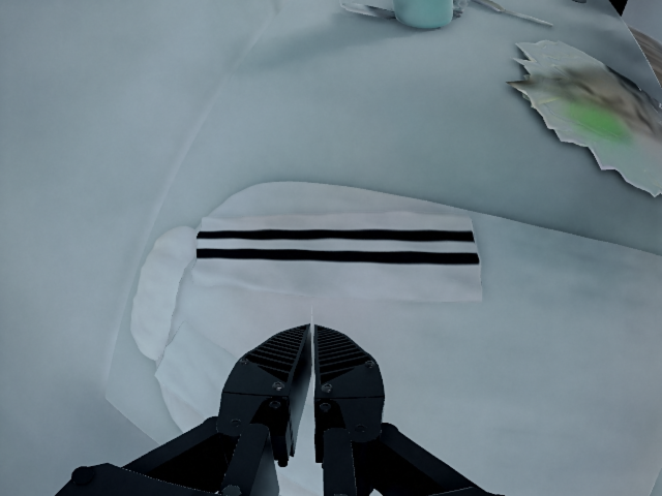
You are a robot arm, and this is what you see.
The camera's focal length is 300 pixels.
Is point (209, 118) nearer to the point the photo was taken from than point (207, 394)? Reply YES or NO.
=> NO
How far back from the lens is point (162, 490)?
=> 3.3 cm
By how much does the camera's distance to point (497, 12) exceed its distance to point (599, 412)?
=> 15.5 cm
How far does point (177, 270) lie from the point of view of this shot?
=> 23.5 cm
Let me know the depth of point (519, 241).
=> 18.8 cm
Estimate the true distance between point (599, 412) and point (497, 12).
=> 47.3 cm
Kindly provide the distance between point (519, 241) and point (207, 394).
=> 26.0 cm
